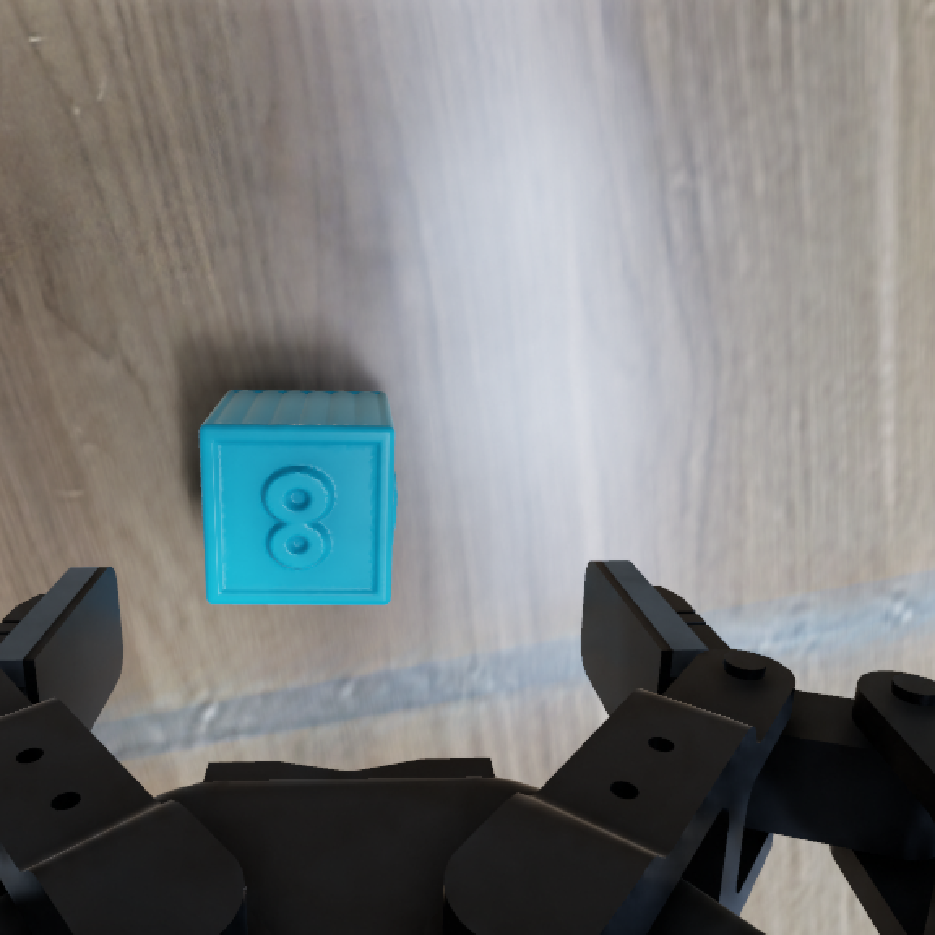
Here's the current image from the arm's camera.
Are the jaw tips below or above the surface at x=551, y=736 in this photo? Above.
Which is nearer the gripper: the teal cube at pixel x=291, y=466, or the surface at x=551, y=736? The teal cube at pixel x=291, y=466.
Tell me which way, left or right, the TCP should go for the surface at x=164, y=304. Left.
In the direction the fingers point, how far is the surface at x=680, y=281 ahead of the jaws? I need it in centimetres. 13.0 centimeters.
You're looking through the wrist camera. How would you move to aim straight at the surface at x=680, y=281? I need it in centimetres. 10.8 centimeters right, 5.5 centimeters up.
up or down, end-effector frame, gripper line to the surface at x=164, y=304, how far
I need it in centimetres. 4.8 centimeters up.
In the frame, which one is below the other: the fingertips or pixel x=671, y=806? Pixel x=671, y=806.
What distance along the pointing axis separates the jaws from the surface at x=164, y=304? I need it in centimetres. 12.9 centimeters.
